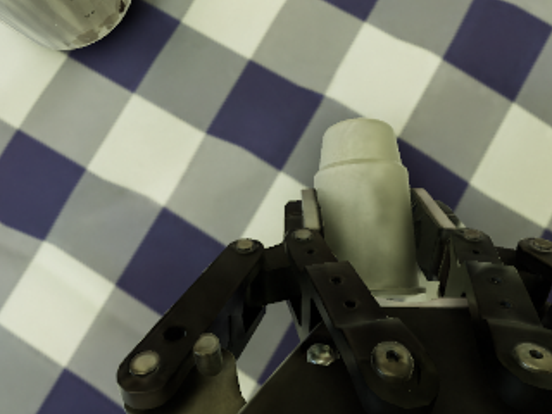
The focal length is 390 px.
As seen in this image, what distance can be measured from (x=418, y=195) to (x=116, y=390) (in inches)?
6.30

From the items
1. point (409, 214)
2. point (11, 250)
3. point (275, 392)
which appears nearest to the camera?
point (275, 392)

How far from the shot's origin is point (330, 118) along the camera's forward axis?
0.630 feet

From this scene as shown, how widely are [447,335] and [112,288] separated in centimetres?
15.2

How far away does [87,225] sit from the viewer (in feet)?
0.618

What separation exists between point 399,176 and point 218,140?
89 millimetres

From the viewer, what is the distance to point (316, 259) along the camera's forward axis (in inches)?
4.42

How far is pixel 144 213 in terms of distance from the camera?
0.619 feet

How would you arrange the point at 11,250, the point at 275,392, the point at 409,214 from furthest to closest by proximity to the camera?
the point at 11,250 → the point at 409,214 → the point at 275,392

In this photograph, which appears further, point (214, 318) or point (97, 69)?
point (97, 69)

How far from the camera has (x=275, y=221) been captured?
18.7cm

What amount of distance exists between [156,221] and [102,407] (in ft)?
0.294

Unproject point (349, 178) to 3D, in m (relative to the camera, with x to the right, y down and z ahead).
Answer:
(0.028, -0.010, 0.147)

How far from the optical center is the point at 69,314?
18.4 centimetres

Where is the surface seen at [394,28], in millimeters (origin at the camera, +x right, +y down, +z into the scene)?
(59, -88, 196)

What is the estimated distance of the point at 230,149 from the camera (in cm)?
19.1

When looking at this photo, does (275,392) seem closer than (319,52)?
Yes

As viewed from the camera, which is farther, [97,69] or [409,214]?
[97,69]

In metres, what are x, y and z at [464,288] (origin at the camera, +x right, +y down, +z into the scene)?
(0.048, 0.021, 0.099)

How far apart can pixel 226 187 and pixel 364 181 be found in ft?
0.235

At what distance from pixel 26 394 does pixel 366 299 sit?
17.8 cm

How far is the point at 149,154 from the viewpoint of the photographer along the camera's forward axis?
0.192 m

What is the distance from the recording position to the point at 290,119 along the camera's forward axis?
0.192 m
